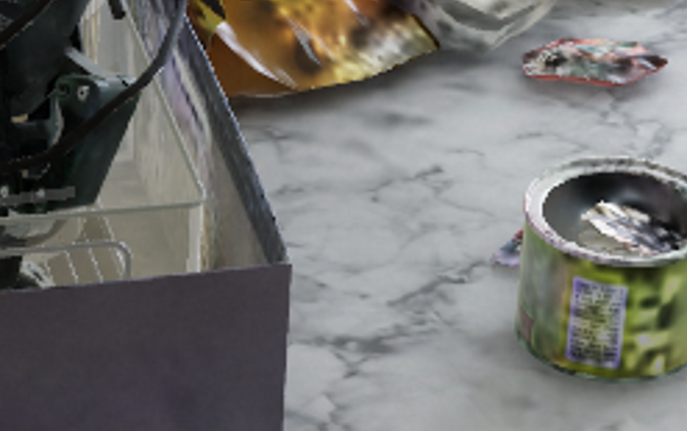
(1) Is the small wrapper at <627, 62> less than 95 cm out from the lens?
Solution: nope
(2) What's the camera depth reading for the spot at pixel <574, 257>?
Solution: 174 cm
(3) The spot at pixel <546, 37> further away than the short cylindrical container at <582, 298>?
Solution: yep
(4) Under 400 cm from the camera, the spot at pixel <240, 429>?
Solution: yep
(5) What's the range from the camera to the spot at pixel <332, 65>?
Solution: 196 cm
